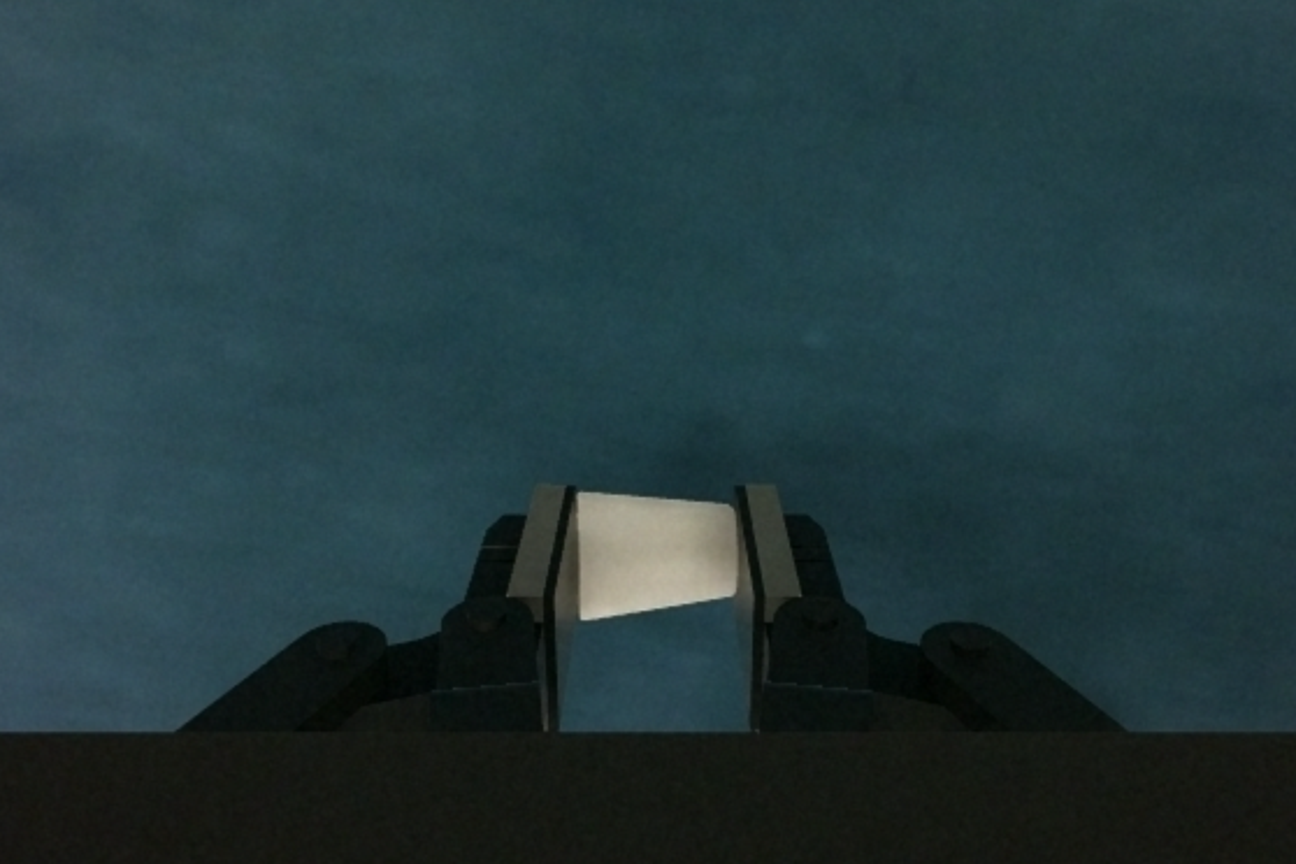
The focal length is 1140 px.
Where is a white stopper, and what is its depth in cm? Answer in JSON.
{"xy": [667, 544], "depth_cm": 18.2}
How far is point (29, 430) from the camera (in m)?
0.221
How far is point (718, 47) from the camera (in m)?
0.197
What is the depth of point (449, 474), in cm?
22.4
